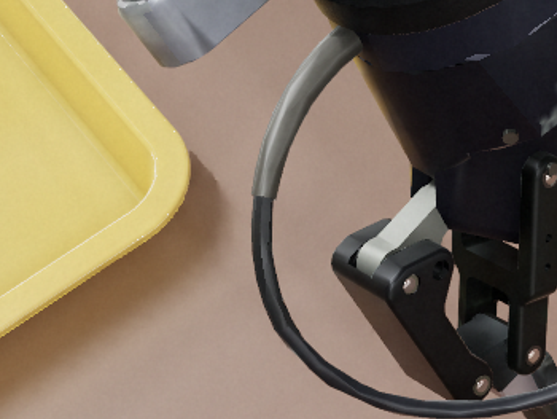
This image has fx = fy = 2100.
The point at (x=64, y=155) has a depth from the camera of 91.6 cm.
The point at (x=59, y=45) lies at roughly 91.3 cm from the camera.
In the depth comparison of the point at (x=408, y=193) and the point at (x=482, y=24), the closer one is the point at (x=482, y=24).
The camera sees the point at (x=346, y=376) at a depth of 54.1 cm.
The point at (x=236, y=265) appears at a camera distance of 86.6 cm.
